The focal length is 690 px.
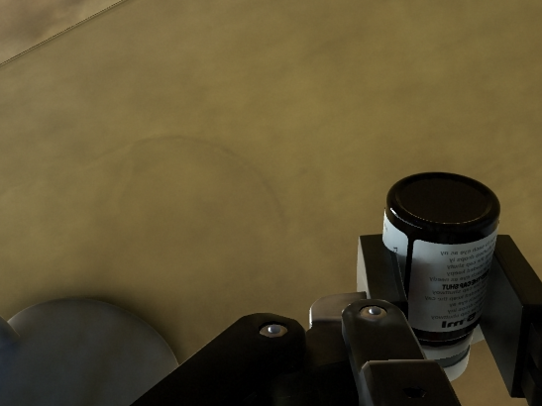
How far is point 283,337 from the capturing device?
11.7 centimetres

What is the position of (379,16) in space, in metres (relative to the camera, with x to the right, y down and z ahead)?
(0.033, -0.057, 0.214)

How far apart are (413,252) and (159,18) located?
0.117m

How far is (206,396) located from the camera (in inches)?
4.01

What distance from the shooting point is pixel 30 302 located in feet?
0.859

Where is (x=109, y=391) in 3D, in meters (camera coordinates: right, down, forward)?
(-0.050, 0.059, 0.216)

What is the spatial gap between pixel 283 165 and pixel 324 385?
0.124 metres

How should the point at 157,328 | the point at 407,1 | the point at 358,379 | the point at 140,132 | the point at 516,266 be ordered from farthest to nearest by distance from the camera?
the point at 157,328 > the point at 140,132 > the point at 407,1 > the point at 516,266 > the point at 358,379

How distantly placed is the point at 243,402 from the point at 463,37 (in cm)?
14.0

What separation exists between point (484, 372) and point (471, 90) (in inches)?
4.44

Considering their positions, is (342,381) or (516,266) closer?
(342,381)

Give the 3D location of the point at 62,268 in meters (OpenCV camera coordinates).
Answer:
(-0.076, 0.024, 0.255)

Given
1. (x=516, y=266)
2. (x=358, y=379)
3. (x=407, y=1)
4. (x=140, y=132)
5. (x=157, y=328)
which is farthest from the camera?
(x=157, y=328)

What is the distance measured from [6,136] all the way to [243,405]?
0.149m

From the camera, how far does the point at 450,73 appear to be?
0.220 meters

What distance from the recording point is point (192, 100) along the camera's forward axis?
227 millimetres

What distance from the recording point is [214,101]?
22.7 centimetres

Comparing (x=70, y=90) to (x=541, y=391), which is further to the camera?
(x=70, y=90)

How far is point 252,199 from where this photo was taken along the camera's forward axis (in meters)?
0.240

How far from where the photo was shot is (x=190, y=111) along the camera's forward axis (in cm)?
22.9

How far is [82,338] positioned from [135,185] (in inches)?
2.15

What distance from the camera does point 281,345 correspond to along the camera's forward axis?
0.377 feet

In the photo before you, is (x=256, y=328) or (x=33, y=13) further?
(x=33, y=13)
